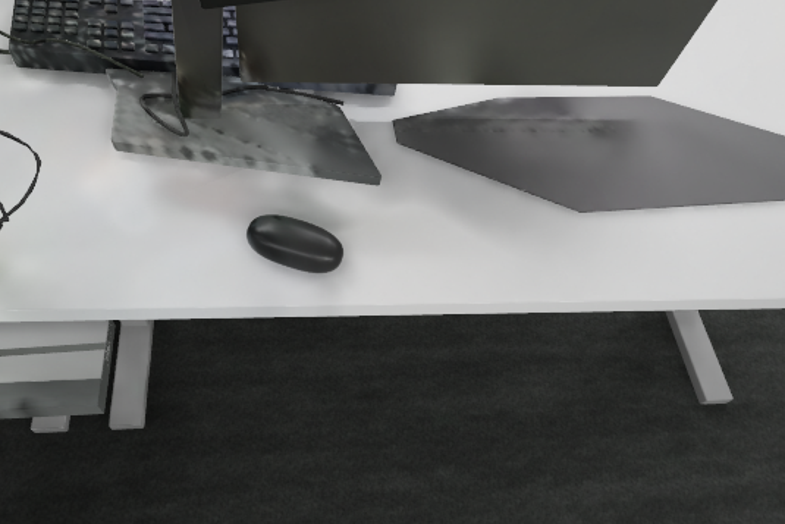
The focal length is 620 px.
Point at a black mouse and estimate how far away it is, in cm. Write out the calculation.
Position in the image: (276, 242)
Edge pixels: (248, 228), (341, 259)
Apparent span = sqrt((341 - 248)^2 + (259 - 228)^2) = 98 px
Actual span ≈ 10.7 cm
Distance from the camera = focal length * actual span / apparent span = 620 * 10.7 / 98 = 67.7 cm
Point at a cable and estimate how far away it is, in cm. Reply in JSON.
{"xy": [44, 40], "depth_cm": 77.5}
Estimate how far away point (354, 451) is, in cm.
135.4
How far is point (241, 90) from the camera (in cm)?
78.6
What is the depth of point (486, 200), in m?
0.751
